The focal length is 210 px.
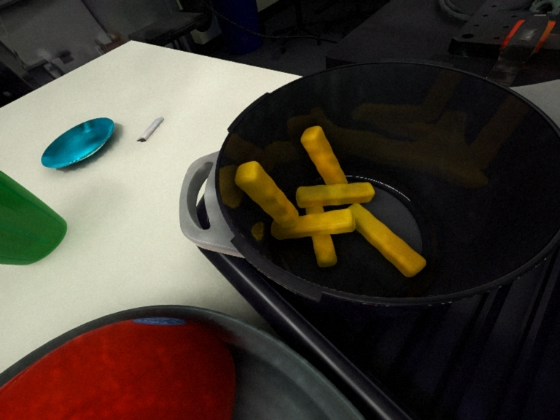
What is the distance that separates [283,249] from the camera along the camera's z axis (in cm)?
14.5

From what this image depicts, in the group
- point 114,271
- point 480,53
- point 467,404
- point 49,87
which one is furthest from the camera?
point 49,87

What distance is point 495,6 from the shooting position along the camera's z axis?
0.244 meters

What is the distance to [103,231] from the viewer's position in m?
0.195

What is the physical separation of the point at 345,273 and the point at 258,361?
68mm

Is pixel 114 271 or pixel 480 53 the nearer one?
pixel 114 271

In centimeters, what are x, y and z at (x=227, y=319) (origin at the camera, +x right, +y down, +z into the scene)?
(-2.4, 5.0, 9.6)

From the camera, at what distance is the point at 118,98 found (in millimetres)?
361

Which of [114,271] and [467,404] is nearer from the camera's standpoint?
[467,404]

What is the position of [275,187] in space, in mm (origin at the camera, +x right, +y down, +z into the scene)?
(-2, -12, 112)

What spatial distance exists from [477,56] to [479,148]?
22.2cm

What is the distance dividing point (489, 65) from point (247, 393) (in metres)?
0.343

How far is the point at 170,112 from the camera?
0.972 ft

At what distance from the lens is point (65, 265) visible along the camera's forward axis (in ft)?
0.598

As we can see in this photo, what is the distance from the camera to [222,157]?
89 mm

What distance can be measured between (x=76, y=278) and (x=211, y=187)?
0.565 ft

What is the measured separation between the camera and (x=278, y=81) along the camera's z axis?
11.28 inches
